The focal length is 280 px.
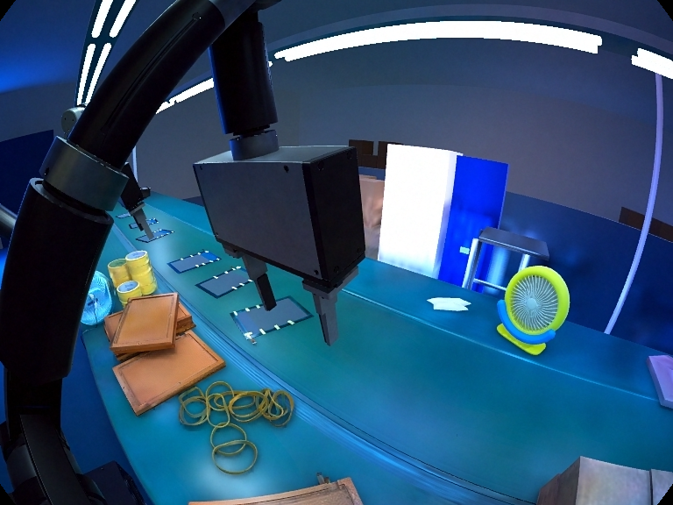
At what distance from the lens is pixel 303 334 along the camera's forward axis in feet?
2.421

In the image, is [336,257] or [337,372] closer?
[336,257]

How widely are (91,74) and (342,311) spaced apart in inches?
58.71

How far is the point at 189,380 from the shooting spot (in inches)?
19.98

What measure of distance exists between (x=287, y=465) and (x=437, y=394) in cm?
35.3

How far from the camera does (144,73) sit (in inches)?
3.41

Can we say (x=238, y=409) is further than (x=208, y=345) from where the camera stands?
No

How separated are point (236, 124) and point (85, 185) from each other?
0.359 ft

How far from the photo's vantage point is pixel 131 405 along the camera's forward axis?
1.335 feet

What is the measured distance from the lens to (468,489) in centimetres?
31.6

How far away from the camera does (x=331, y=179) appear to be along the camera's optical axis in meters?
0.157

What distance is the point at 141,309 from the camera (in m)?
0.658

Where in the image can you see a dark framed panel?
(250, 327)

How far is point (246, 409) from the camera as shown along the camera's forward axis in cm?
48.1

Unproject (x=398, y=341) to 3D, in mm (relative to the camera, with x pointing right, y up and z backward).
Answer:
(167, -241, -724)

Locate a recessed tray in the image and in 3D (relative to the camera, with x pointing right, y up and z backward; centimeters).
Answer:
(180, 371), at (-35.6, -27.0, -53.2)

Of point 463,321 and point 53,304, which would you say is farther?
point 463,321

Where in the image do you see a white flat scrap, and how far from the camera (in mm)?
(444, 305), 869 mm

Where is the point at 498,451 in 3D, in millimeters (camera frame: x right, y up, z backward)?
(311, -382, -383)

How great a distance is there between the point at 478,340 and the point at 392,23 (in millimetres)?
989
